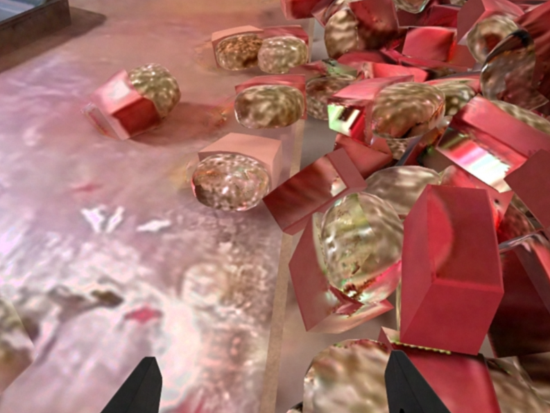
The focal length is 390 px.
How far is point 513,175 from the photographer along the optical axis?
253mm

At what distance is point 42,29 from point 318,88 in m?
0.520

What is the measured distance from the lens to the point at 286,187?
0.885 feet

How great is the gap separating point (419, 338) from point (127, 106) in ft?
1.228

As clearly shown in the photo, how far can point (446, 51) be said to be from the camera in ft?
1.322

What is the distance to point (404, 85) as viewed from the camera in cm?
33.4

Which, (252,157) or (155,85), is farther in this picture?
(155,85)

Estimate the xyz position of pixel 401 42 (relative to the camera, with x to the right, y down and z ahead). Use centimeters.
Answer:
(15.2, -19.5, 46.8)

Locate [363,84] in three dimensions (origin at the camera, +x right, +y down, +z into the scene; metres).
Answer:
(0.081, -0.111, 0.357)

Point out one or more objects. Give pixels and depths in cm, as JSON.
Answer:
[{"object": "red box", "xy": [487, 149], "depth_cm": 26.3}]

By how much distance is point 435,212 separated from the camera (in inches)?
7.12

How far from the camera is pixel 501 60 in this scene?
0.317 meters

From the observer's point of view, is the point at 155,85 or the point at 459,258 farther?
the point at 155,85

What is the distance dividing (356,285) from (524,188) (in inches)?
4.93

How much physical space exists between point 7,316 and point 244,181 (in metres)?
0.200

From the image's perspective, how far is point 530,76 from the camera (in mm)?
291

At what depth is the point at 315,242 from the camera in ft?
0.841

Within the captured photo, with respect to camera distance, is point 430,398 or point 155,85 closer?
point 430,398
